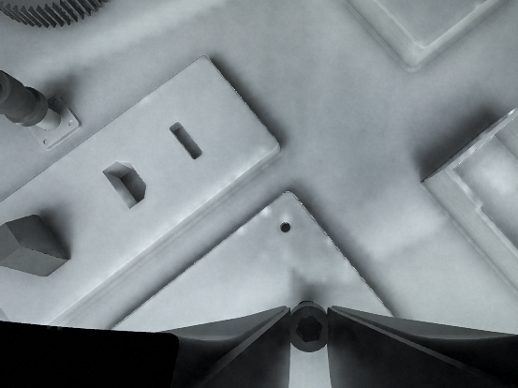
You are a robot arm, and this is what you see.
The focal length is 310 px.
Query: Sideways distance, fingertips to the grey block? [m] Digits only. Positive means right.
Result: -0.09
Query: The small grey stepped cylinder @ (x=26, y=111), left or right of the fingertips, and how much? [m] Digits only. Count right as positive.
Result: -0.10
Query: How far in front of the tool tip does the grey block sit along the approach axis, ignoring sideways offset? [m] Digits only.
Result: 0.02
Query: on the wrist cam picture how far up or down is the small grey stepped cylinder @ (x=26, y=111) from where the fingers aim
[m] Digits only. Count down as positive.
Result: -0.05
